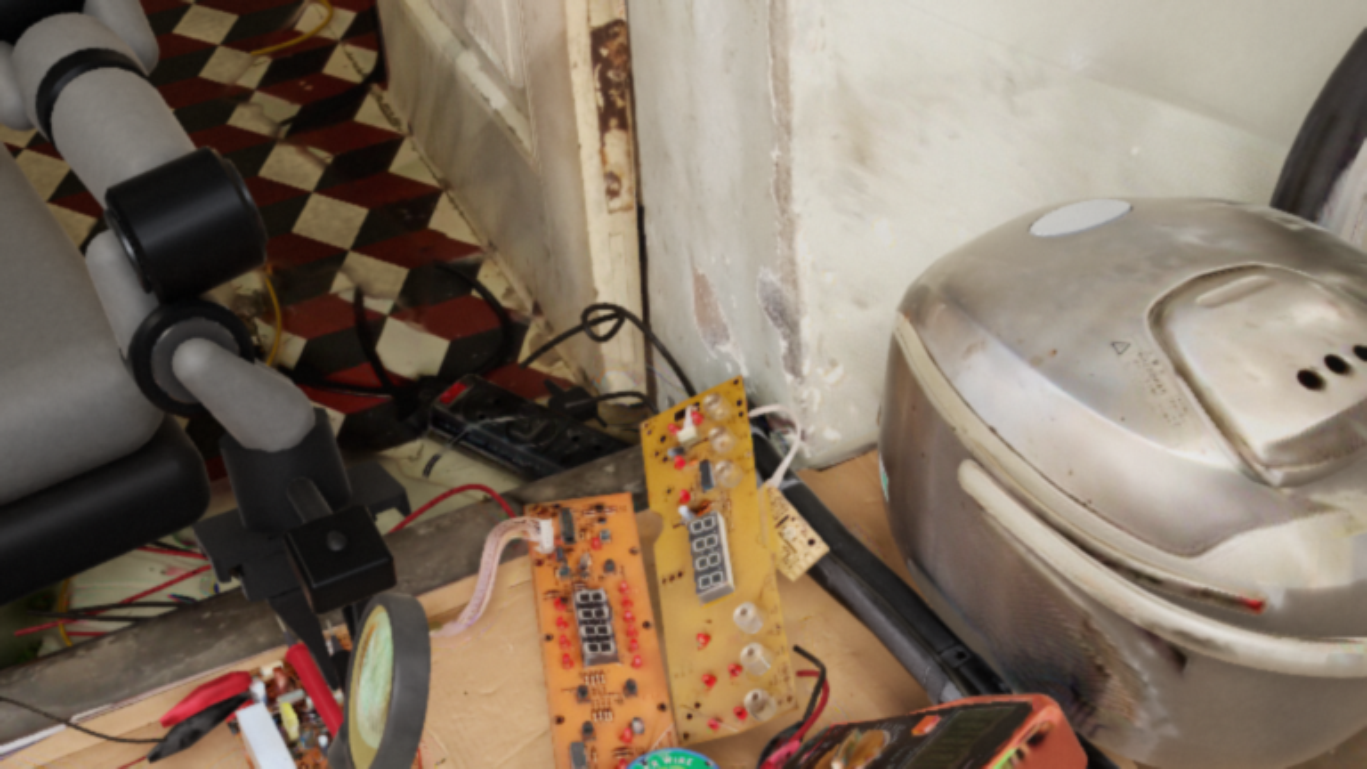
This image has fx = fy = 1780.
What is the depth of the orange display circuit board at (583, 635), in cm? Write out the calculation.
Physical size: about 6.5 cm
Opposite edges: (539, 641), (654, 626)
Size in the image = sqrt((654 - 539)^2 + (641 - 626)^2) = 116 px
Depth = focal length * physical size / size in the image = 1780 * 6.5 / 116 = 99.7 cm
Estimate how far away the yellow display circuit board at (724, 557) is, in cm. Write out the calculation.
Physical size: about 9.9 cm
Opposite edges: (657, 566), (827, 545)
Size in the image = sqrt((827 - 657)^2 + (566 - 545)^2) = 171 px
Depth = focal length * physical size / size in the image = 1780 * 9.9 / 171 = 103.1 cm
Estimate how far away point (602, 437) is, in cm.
128.7
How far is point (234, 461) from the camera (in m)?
0.885
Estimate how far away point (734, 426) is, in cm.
105.5
